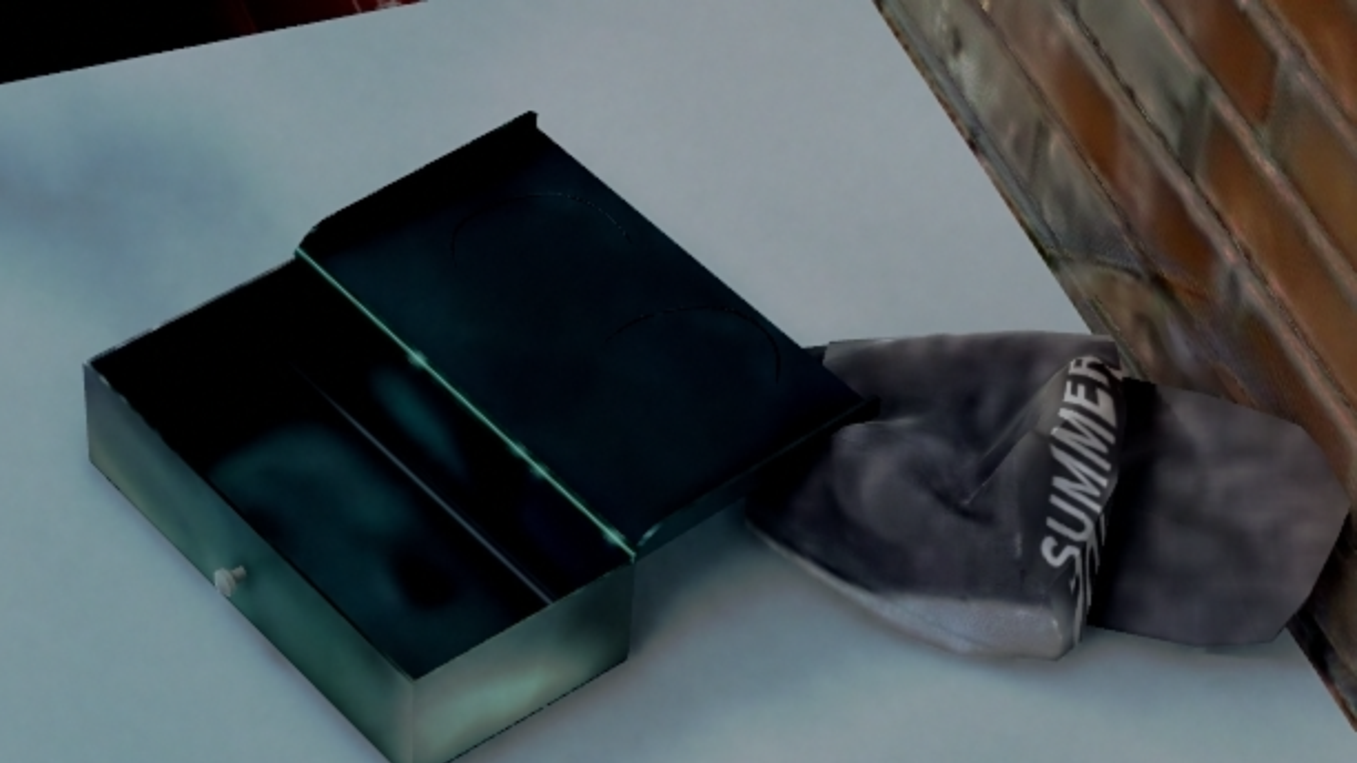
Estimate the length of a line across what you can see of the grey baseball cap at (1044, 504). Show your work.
Real span ~ 14.3 cm
Endpoints: (1037, 658), (1054, 330)
Span in the image = sqrt((1054 - 1037)**2 + (658 - 330)**2) = 328 px
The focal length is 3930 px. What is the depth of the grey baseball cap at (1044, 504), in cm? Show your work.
Depth = focal length * real span / span in the image = 3930 * 14.3 / 328 = 171.3 cm
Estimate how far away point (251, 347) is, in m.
1.807
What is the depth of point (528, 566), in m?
1.736
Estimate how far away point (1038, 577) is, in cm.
167.9
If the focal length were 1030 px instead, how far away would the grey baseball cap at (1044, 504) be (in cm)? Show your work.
Depth = focal length * real span / span in the image = 1030 * 14.3 / 328 = 44.9 cm
